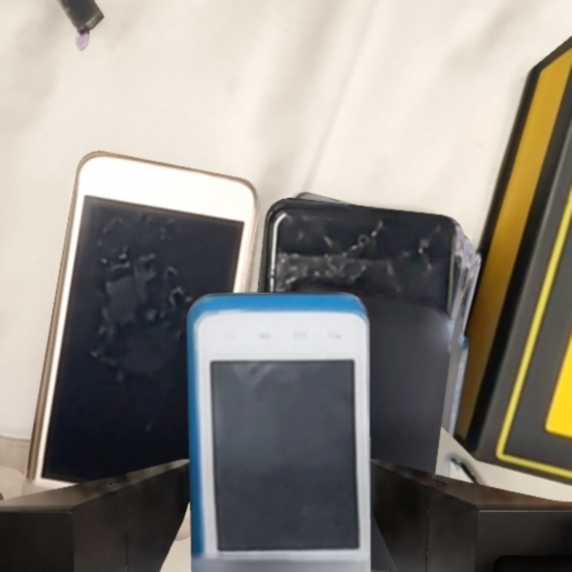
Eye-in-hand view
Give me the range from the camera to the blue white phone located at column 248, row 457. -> 142 mm.
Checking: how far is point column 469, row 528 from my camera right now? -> 82 mm.
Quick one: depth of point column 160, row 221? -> 166 mm.
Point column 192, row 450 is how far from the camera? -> 142 mm.
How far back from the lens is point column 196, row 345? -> 141 mm.
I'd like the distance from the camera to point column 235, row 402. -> 141 mm.
